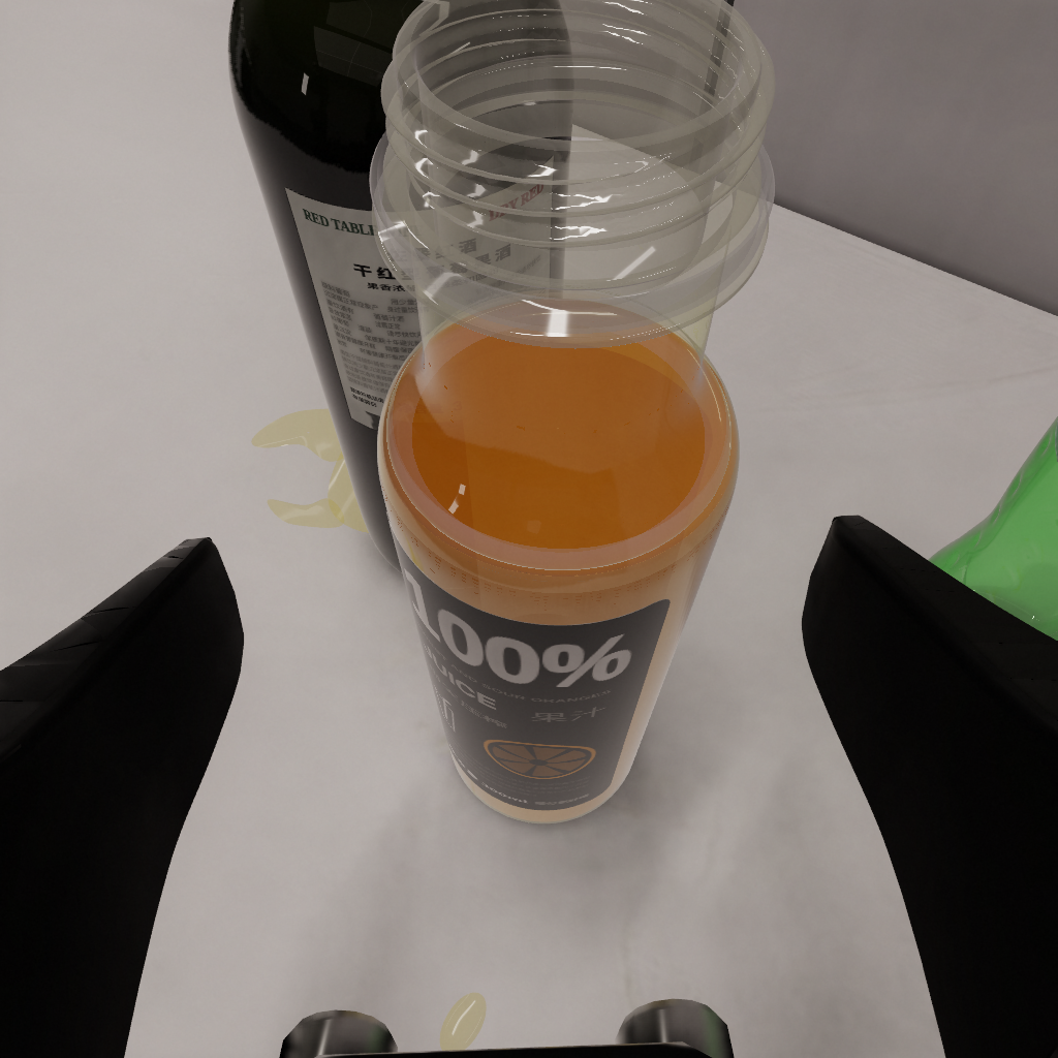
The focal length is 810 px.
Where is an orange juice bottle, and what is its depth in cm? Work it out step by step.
Position in the image: (550, 580)
Edges: (382, 409), (734, 412)
Size in pixels = √((734 - 382)² + (412 - 409)²) = 352 px
True size ≈ 4.8 cm
Distance from the camera = focal length · true size / size in pixels = 810 · 4.8 / 352 = 11.0 cm
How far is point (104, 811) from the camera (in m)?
0.086
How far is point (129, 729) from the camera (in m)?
0.092
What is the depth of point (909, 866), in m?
0.096
